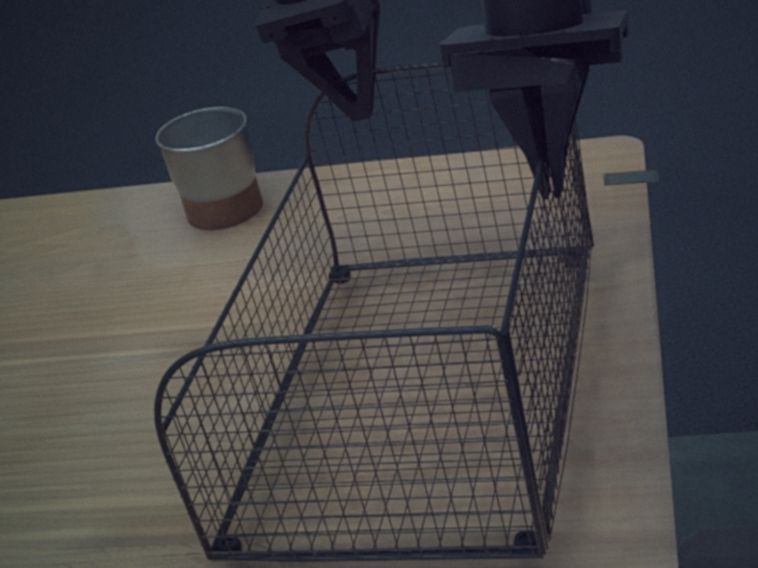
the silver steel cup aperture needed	72 millimeters
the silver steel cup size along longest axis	110 millimeters
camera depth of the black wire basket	714 millimeters
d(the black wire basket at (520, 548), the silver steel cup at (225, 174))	505 millimeters
